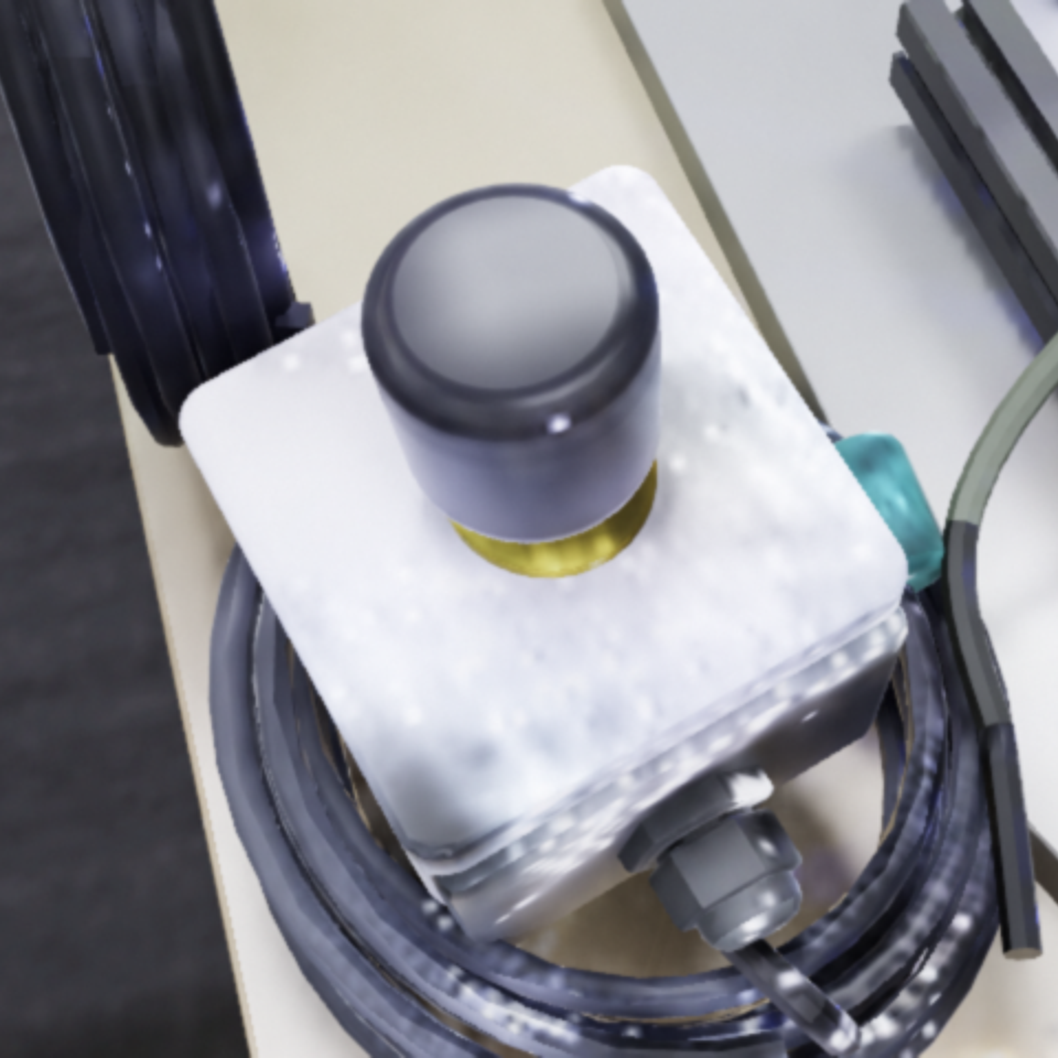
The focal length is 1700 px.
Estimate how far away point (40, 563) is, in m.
1.275
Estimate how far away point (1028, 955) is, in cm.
25.2
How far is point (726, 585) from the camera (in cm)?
22.4
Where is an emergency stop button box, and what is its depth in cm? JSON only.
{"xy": [635, 633], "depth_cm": 22.1}
